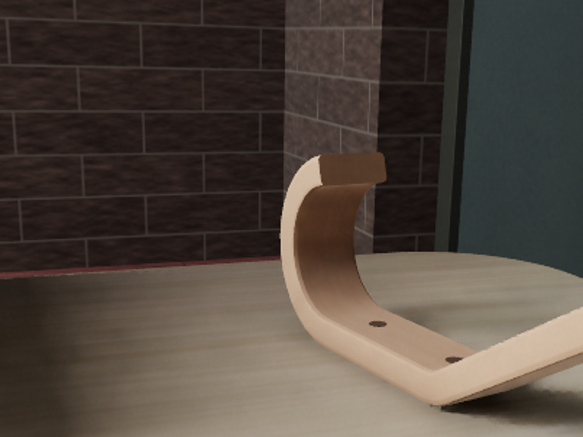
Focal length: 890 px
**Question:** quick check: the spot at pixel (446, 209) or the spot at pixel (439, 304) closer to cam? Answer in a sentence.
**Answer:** In the comparison between the spot at pixel (446, 209) and the spot at pixel (439, 304), the closer to the camera is the spot at pixel (439, 304).

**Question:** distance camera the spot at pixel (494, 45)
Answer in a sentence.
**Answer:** The spot at pixel (494, 45) lies at roughly 167.7 centimeters from the camera.

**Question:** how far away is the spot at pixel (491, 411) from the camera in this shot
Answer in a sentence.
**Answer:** From the look of it, the spot at pixel (491, 411) is 23.0 centimeters from the camera.

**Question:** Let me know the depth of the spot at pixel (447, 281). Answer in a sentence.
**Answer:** In camera coordinates, the spot at pixel (447, 281) has a depth of 36.2 centimeters.

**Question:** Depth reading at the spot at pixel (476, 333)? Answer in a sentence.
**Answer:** The distance from the camera to the spot at pixel (476, 333) is 29.5 centimeters.

